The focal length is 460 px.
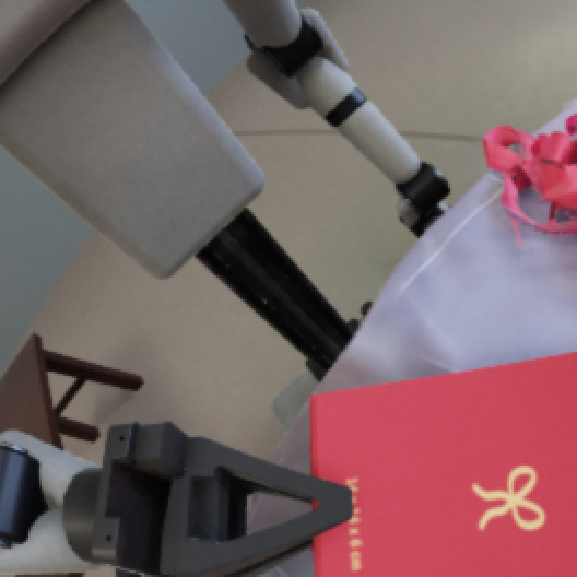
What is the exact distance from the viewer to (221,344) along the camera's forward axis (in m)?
1.654

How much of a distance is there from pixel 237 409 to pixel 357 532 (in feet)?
4.319

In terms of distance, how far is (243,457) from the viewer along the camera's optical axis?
200 mm

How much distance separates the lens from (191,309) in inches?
73.69

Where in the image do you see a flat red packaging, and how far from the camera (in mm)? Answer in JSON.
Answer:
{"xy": [451, 479], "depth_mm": 177}

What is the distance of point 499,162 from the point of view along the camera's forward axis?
329mm

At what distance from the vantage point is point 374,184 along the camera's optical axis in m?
1.708

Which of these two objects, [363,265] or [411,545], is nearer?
[411,545]

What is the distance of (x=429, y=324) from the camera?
0.292 m

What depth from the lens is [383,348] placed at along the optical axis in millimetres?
301

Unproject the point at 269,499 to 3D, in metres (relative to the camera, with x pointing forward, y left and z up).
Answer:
(0.282, 0.015, -0.138)

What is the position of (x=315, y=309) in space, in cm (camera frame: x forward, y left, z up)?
(81.1, -4.8, -3.7)

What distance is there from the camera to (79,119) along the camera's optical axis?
0.369 metres

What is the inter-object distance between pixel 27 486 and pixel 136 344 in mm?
1835

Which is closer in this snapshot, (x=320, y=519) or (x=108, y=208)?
(x=320, y=519)

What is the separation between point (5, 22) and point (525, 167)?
409 millimetres

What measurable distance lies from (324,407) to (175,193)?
0.308 meters
